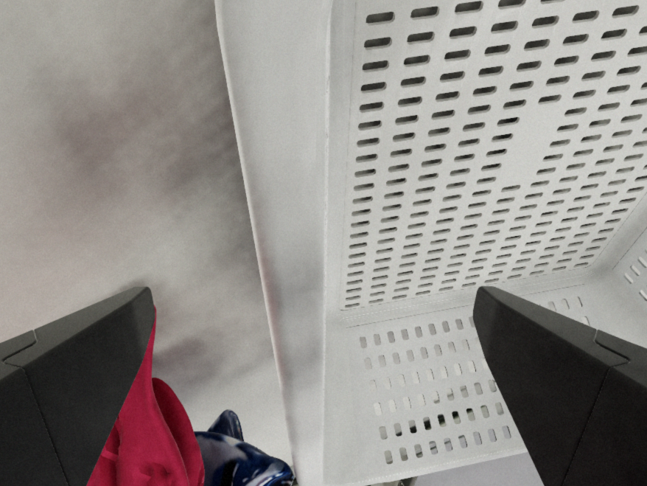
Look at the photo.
<question>If you stretched a string from pixel column 333, row 366 straight to the white plastic basket at column 307, row 163, how long would it be?
A: 0.262 m B: 0.168 m</question>
<answer>A: 0.262 m</answer>
<question>Let me know the depth of the white plastic basket at column 307, row 163.
A: 0.041 m B: 0.434 m C: 0.091 m D: 0.198 m</question>
<answer>C: 0.091 m</answer>
<question>Does pixel column 155, row 343 lie beyond 0.67 m of the camera?
A: No B: Yes</question>
<answer>A: No</answer>
<question>Say the depth of pixel column 333, row 366.
A: 0.336 m B: 1.008 m C: 1.747 m D: 0.582 m</question>
<answer>A: 0.336 m</answer>
<question>delta depth pixel column 164, row 231 vs pixel column 376, row 136?
A: 0.036 m B: 0.021 m</question>
<answer>A: 0.036 m</answer>
<question>Say whether pixel column 284, row 241 sits closer to the lens than pixel column 26, row 447 does.
A: No B: Yes</question>
<answer>A: No</answer>
